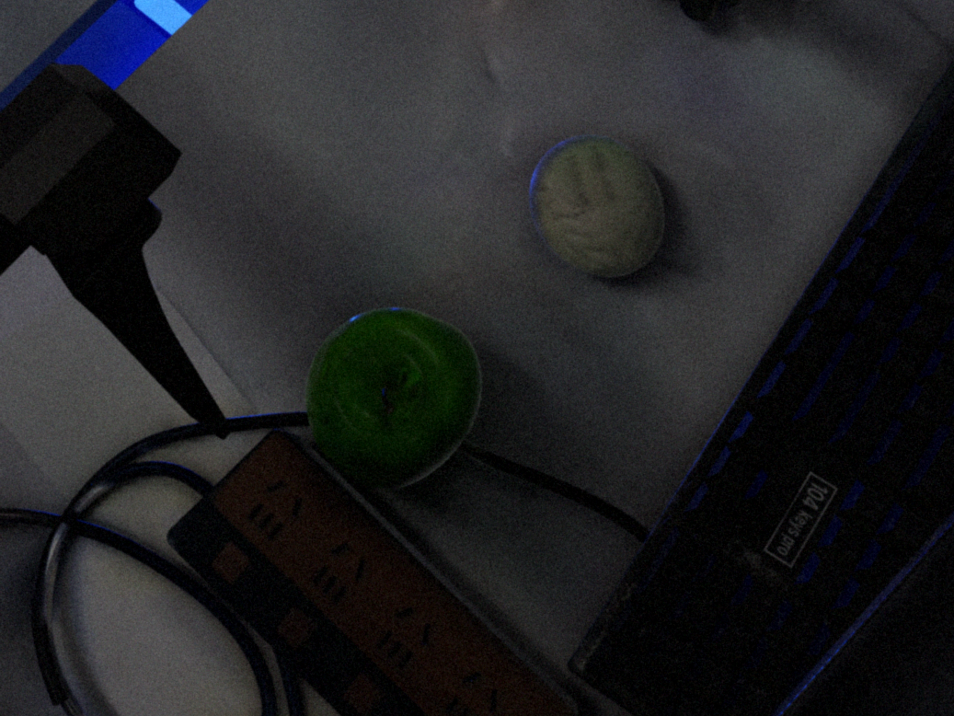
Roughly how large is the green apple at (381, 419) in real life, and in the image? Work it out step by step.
Physical size ≈ 7.9 cm
Opposite edges: (357, 481), (424, 312)
Apparent size = sqrt((424 - 357)^2 + (481 - 312)^2) = 182 px
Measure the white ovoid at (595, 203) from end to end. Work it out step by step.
Physical size ≈ 7.1 cm
Opposite edges: (564, 140), (630, 273)
Apparent size = sqrt((630 - 564)^2 + (273 - 140)^2) = 148 px
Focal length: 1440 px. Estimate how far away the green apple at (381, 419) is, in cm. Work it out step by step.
Depth = focal length * physical size / apparent size = 1440 * 7.9 / 182 = 62.5 cm
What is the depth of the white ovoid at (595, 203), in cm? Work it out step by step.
Depth = focal length * physical size / apparent size = 1440 * 7.1 / 148 = 69.1 cm
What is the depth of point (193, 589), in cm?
66.5
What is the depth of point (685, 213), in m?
0.716
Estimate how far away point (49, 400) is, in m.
0.693
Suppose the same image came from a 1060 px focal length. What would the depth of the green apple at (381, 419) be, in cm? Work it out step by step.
Depth = focal length * physical size / apparent size = 1060 * 7.9 / 182 = 46.0 cm
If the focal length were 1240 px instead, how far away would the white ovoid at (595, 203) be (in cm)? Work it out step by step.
Depth = focal length * physical size / apparent size = 1240 * 7.1 / 148 = 59.5 cm
